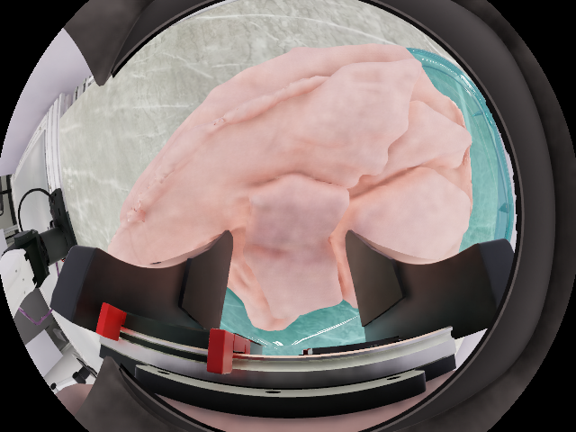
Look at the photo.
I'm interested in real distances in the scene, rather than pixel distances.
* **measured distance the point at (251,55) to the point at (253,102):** 136 mm.
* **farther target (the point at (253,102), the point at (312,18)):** The point at (312,18).
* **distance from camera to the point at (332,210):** 120 mm.
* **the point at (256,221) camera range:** 125 mm.
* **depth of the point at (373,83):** 76 mm.
